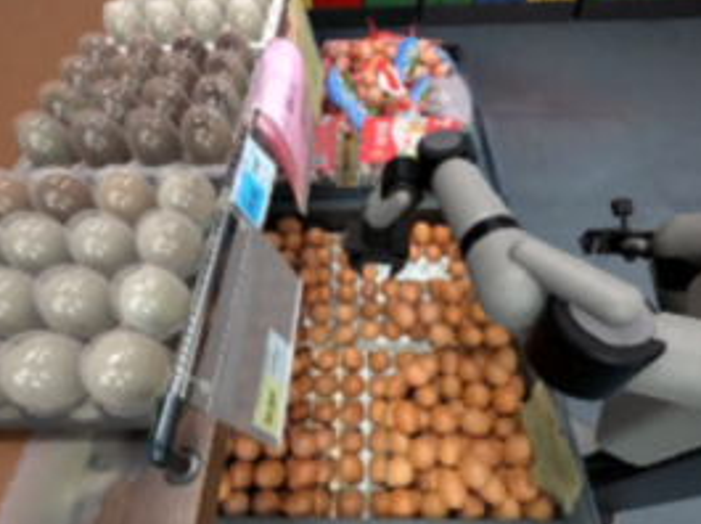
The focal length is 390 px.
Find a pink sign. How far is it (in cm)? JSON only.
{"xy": [289, 115], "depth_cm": 37.0}
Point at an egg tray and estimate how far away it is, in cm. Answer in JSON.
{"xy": [54, 244], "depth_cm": 26.3}
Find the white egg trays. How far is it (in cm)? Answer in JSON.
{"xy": [366, 488], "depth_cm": 62.4}
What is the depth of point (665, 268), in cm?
64.0
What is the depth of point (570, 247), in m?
1.897
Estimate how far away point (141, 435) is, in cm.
23.6
